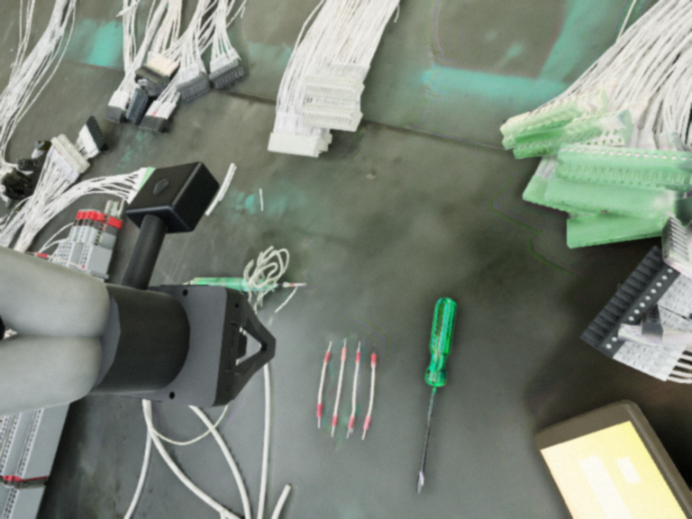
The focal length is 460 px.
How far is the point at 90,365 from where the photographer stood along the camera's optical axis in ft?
0.700

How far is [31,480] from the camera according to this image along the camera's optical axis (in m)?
0.520

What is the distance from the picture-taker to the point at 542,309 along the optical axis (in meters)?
0.336

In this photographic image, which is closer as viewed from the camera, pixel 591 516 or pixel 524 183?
pixel 591 516

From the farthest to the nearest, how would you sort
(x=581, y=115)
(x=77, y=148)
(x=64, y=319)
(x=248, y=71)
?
(x=77, y=148) > (x=248, y=71) > (x=581, y=115) > (x=64, y=319)

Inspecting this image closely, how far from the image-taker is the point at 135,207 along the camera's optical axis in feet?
0.894

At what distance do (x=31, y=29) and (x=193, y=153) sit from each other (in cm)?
67.5

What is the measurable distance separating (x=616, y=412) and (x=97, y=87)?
81.7 centimetres

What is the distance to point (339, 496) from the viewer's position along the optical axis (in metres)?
0.370

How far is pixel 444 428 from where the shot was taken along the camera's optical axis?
0.346 m

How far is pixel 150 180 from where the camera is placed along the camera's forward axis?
0.288 metres

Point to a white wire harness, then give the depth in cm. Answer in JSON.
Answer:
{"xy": [135, 104], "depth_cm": 64.1}

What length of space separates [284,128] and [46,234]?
46.0cm

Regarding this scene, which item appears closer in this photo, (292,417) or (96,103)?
(292,417)

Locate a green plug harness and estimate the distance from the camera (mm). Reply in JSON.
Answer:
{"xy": [620, 164], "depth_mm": 296}

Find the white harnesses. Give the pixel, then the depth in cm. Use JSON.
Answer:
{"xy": [317, 111], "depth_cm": 42.9}

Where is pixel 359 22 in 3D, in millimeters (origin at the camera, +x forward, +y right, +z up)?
(455, 14, 234)

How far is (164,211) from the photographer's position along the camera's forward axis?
26.2cm

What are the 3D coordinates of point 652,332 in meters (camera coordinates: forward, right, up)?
(0.245, 0.162, -0.039)

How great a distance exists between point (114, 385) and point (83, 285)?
0.051 m
